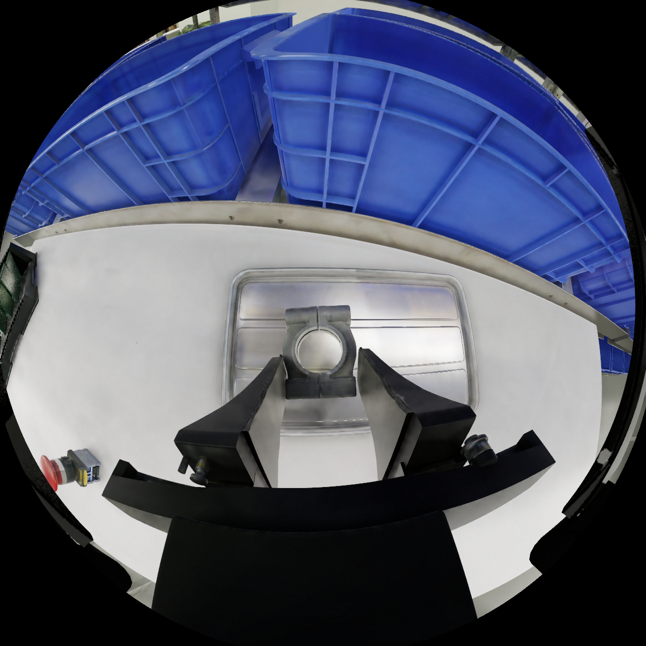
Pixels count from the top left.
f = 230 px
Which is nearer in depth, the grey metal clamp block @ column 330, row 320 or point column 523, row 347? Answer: the grey metal clamp block @ column 330, row 320
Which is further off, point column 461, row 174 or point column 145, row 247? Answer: point column 145, row 247
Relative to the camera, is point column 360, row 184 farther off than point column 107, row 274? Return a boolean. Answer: false
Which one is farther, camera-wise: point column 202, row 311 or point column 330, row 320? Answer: point column 202, row 311
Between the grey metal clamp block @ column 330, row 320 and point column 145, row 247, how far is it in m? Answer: 0.264 m
